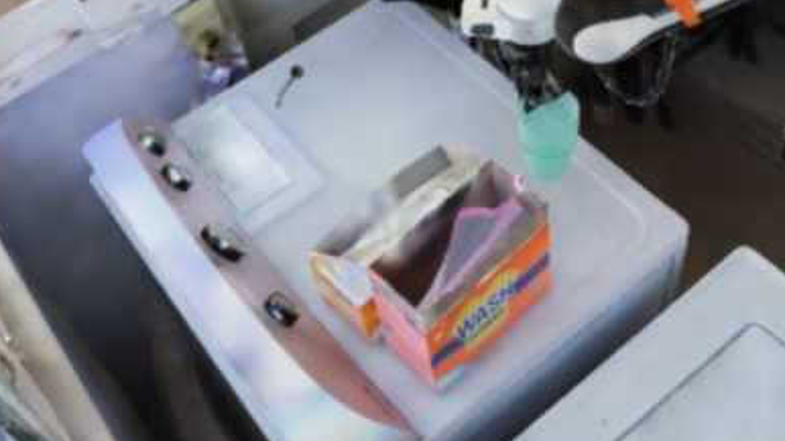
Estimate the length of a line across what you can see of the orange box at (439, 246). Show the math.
Actual size: about 26.3 cm
Edge pixels: (381, 185), (512, 323)
Size in the image = sqrt((512 - 381)^2 + (323 - 185)^2) = 190 px
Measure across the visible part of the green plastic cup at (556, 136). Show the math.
Actual size: about 8.0 cm
Edge pixels: (519, 136), (577, 136)
Size in the image = 577 - 519 = 58 px
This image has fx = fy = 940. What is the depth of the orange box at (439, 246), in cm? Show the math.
Distance from the camera = focal length * actual size / size in the image = 940 * 26.3 / 190 = 130.1 cm
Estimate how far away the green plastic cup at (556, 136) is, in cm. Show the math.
Distance from the camera = focal length * actual size / size in the image = 940 * 8.0 / 58 = 129.7 cm
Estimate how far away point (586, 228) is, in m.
1.402
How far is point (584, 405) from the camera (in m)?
1.235
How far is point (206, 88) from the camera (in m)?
1.743
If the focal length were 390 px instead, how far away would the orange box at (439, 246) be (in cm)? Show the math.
Distance from the camera = focal length * actual size / size in the image = 390 * 26.3 / 190 = 54.0 cm
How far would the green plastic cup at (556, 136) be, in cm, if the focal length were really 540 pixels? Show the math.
Distance from the camera = focal length * actual size / size in the image = 540 * 8.0 / 58 = 74.5 cm
